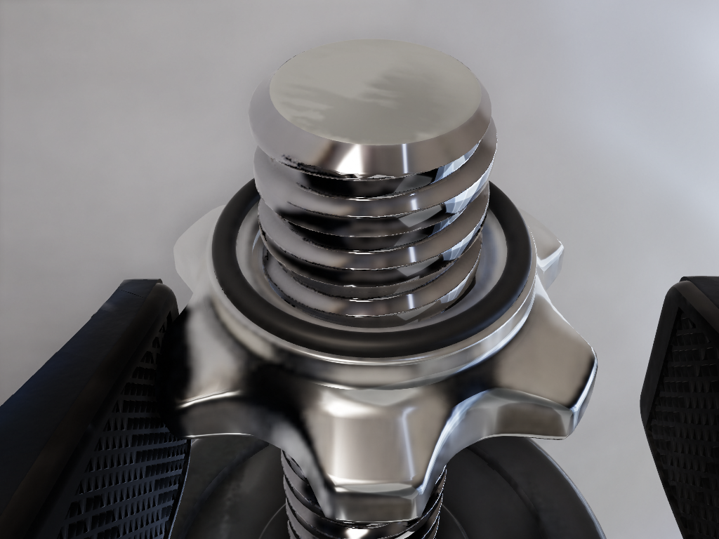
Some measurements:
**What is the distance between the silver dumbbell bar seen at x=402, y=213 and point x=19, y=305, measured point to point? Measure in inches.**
3.3 in

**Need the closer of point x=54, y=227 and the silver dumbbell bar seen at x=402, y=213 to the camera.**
The silver dumbbell bar seen at x=402, y=213

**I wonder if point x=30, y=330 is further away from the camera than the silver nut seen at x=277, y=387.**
Yes

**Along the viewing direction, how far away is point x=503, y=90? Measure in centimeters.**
14.8 cm

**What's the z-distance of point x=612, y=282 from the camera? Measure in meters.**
0.211 m

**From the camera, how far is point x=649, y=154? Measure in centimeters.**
18.2 cm

